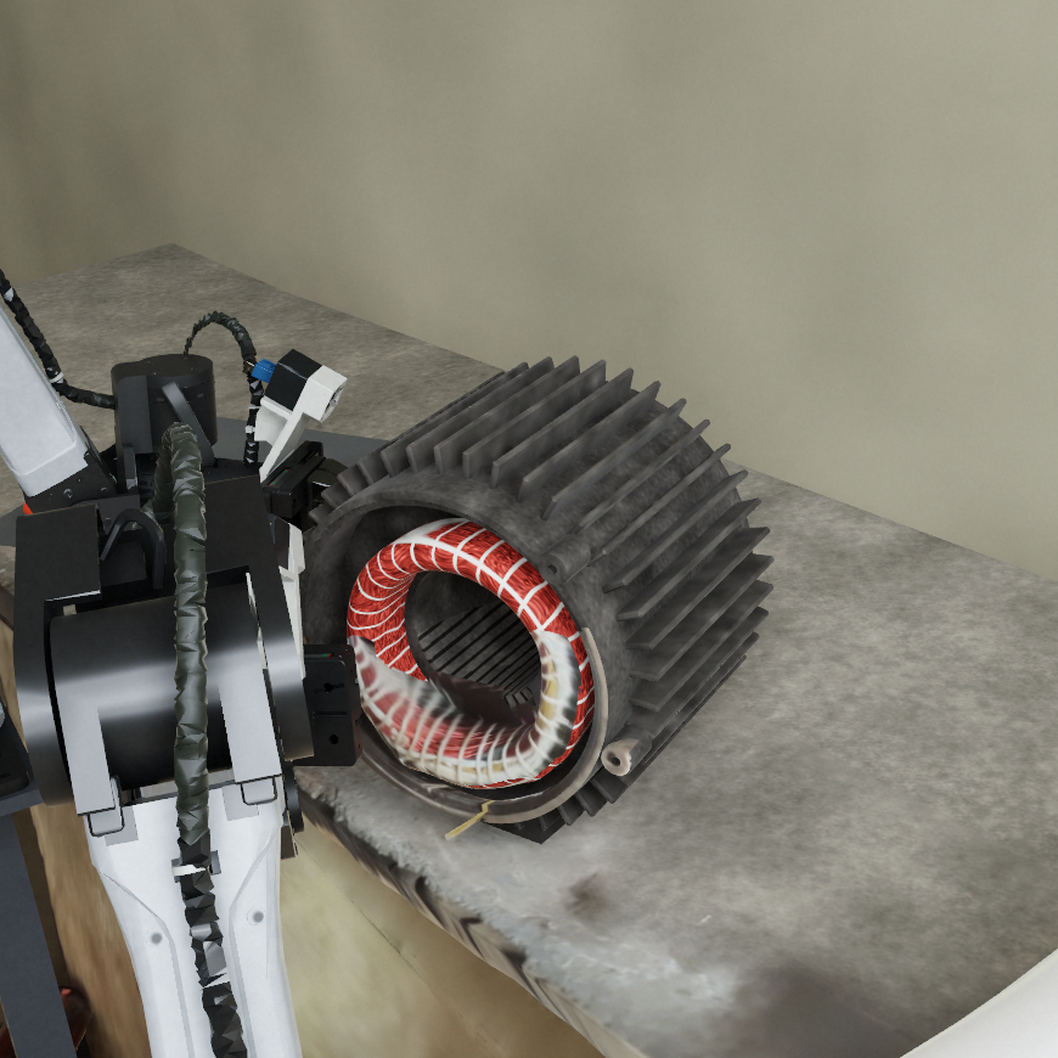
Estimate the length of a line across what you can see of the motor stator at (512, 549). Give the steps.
Actual size ≈ 25.0 cm
Opposite edges: (429, 416), (648, 765)
Size in the image = √((648 - 429)² + (765 - 416)²) = 412 px
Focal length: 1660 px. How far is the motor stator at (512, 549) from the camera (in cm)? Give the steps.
Depth = focal length × actual size / size in the image = 1660 × 25.0 / 412 = 100.7 cm
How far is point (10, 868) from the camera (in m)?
1.28
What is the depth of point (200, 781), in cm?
51.7
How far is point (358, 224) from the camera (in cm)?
201.9
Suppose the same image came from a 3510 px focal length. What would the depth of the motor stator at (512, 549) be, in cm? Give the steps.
Depth = focal length × actual size / size in the image = 3510 × 25.0 / 412 = 213.0 cm
